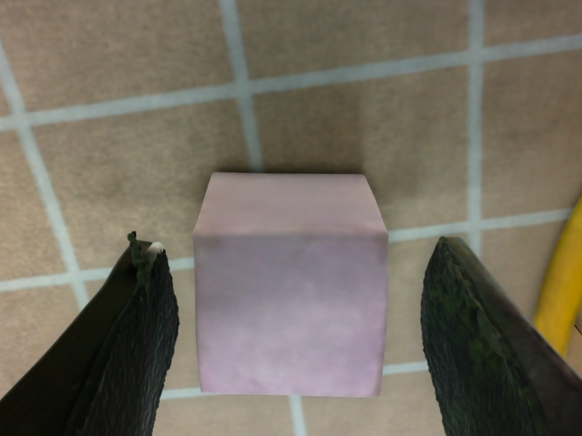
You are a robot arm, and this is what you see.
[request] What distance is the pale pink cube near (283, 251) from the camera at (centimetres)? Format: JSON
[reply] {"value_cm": 9.5}
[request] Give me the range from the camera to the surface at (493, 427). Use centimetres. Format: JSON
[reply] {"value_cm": 8.1}
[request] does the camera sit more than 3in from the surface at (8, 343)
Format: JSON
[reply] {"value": true}
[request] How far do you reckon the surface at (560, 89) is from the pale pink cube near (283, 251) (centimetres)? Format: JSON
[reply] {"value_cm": 7.0}
